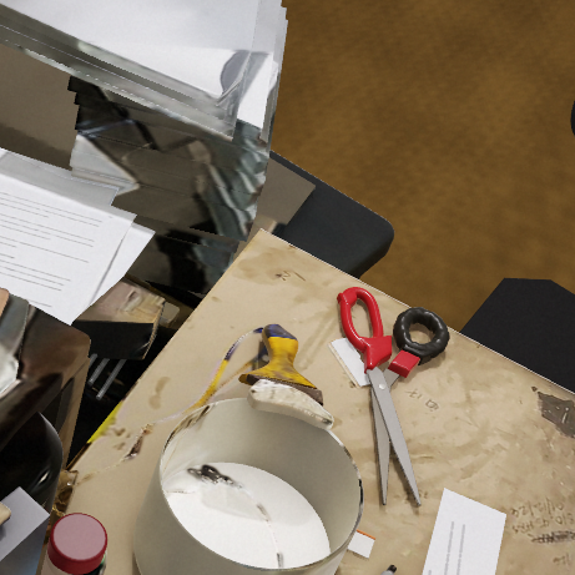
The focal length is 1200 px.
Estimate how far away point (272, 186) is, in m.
1.75
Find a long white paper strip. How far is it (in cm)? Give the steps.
Location: (454, 551)
Endpoints: (433, 531), (499, 547)
Span in the image = sqrt((499 - 433)^2 + (547 - 531)^2) = 68 px
Real span ≈ 5.5 cm
Distance = focal length * real span / span in the image = 1200 * 5.5 / 68 = 97.1 cm
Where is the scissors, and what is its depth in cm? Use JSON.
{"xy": [383, 381], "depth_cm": 104.0}
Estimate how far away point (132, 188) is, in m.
1.36
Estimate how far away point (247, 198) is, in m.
1.36
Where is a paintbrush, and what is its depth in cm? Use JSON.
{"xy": [272, 379], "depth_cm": 93.6}
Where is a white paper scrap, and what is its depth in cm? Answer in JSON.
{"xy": [348, 353], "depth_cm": 106.4}
